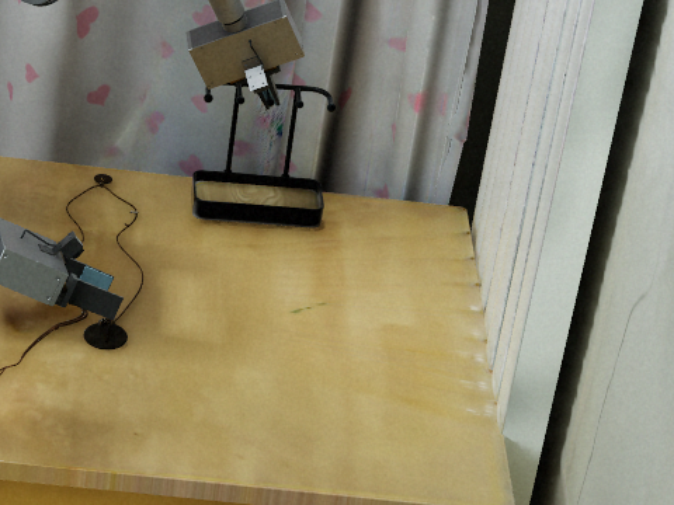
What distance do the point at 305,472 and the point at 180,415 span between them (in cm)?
19.1

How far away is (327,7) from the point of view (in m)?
3.437

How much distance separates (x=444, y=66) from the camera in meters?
3.526

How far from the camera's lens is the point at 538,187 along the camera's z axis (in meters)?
2.958

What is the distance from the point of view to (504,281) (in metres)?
3.129

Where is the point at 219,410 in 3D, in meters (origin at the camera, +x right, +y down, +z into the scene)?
(-0.155, 0.209, 3.007)

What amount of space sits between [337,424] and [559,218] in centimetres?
41.4

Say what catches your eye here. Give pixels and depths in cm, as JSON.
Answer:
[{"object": "black jewelry stand", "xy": [285, 191], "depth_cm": 349.7}, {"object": "cord necklace", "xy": [104, 337], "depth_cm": 310.3}]

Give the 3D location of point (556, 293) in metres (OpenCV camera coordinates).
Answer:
(0.284, 0.053, 2.938)

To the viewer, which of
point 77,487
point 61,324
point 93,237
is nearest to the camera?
point 77,487

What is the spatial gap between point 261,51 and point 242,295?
0.358 metres

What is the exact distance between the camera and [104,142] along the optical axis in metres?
3.708

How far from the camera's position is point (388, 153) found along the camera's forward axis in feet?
11.916

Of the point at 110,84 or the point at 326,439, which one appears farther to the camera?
the point at 110,84

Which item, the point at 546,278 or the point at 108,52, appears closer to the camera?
the point at 546,278

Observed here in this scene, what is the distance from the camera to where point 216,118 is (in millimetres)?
3609

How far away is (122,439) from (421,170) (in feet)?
2.914

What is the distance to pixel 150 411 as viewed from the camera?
2.982m
